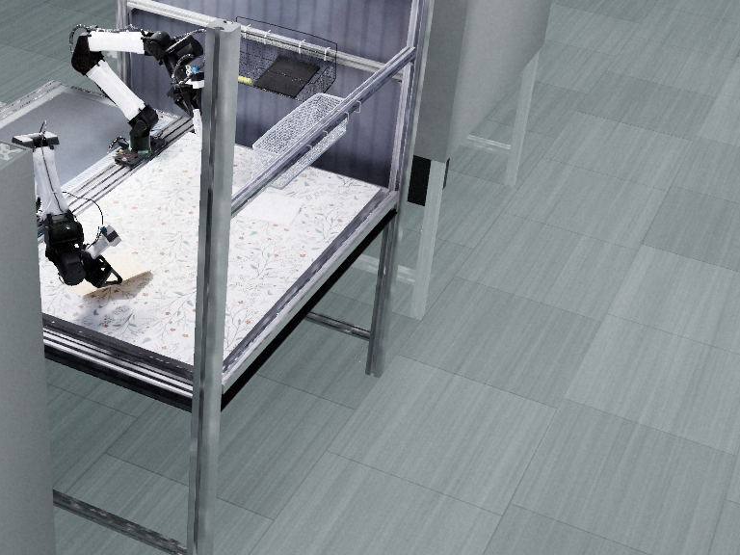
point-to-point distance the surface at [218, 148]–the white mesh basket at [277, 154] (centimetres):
48
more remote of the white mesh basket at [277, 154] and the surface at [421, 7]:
surface at [421, 7]
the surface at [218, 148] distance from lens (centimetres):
261
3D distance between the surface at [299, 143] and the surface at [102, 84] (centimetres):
99
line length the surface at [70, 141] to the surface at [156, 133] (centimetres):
28
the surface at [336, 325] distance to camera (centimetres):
432
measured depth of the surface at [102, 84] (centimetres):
382
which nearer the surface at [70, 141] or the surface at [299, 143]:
surface at [299, 143]
